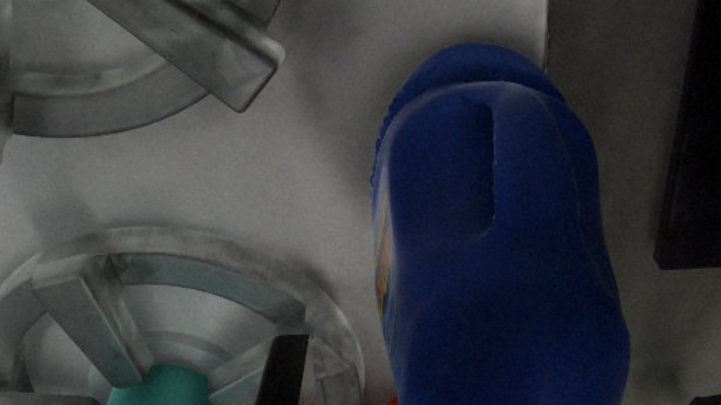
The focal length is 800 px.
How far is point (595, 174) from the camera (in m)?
0.185
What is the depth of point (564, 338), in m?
0.135
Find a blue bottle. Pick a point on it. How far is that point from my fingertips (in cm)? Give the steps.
Where the fingertips would meet: pixel (517, 340), depth ≈ 16.8 cm
Blue bottle: pixel (530, 266), depth ≈ 13.9 cm
Forward = object depth - fingertip depth = 13.9 - 16.8 = -2.9 cm
Right of the fingertips ≈ -0.3 cm
Down from the fingertips ≈ -1.9 cm
Total distance = sqrt(forward^2 + right^2 + down^2) = sqrt((-2.9)^2 + (-0.3)^2 + (-1.9)^2) = 3.5 cm
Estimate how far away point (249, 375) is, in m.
0.244
